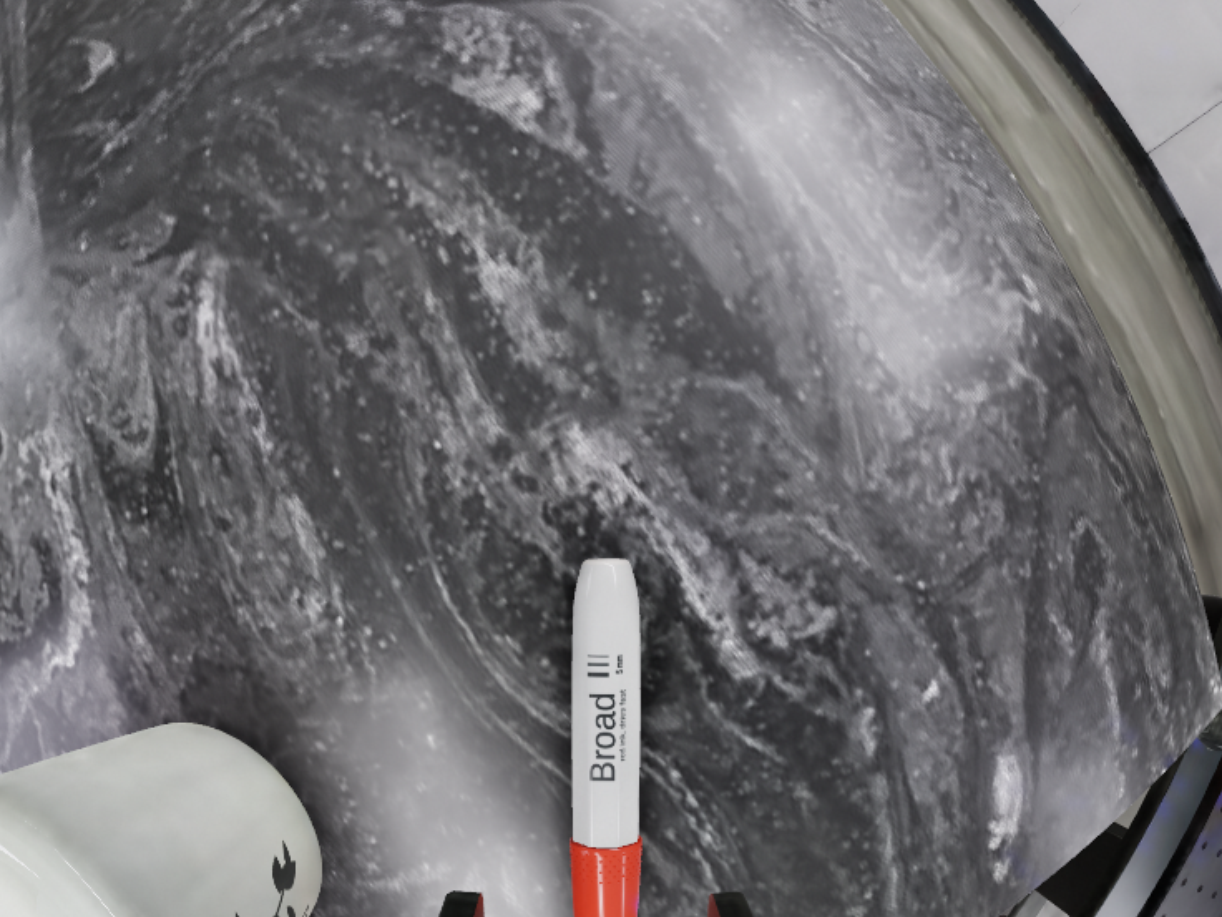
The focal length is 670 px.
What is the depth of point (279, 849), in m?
0.161
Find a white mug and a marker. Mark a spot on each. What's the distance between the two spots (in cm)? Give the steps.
White mug: at (153, 907), depth ≈ 10.1 cm
Marker: at (598, 705), depth ≈ 18.4 cm
Offset in the image plane ≈ 10.1 cm
Depth offset = 18.4 - 10.1 = 8.3 cm
Total distance = √(offset in the image plane² + depth offset²) = √(10.1² + 8.3²) = 13.1 cm
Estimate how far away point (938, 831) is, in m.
0.193
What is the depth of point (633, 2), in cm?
22.2
